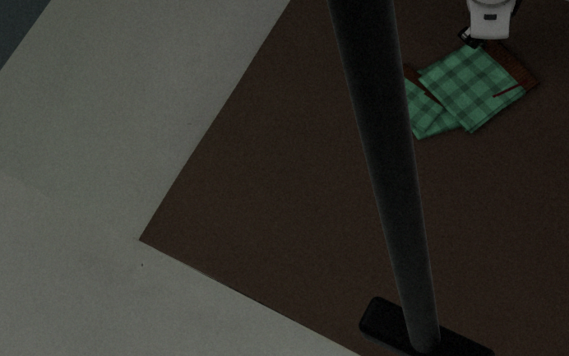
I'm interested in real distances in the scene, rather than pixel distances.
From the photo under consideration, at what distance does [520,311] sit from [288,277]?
40.5 centimetres

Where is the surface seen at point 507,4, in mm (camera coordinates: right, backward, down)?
(369, -1592, -287)

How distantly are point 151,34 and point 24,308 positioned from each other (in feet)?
2.003

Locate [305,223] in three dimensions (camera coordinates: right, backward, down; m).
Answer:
(0.038, -1.760, 0.082)

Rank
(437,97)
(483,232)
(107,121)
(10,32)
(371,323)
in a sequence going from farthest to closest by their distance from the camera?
(10,32) > (107,121) > (437,97) > (483,232) > (371,323)

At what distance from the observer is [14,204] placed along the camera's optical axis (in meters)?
1.892

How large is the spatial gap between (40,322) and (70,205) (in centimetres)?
23.1

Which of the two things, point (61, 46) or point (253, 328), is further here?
point (61, 46)

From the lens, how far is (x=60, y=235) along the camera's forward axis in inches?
72.60

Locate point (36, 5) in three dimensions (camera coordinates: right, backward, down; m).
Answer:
(-0.778, -3.067, -0.542)

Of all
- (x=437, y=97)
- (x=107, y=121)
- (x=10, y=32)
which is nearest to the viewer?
(x=437, y=97)

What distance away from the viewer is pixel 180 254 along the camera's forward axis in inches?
70.06

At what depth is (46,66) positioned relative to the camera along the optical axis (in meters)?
2.018

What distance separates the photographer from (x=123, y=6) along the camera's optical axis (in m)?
2.047

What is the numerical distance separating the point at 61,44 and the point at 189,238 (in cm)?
54.4

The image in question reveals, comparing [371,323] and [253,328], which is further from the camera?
[253,328]

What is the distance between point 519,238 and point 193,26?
79.1 centimetres

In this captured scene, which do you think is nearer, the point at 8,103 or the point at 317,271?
the point at 317,271

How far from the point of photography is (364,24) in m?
0.319

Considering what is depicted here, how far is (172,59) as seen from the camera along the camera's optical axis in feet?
6.457

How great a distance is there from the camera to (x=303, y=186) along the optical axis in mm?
1792

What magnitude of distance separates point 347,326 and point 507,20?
0.582 m

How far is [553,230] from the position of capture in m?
1.668
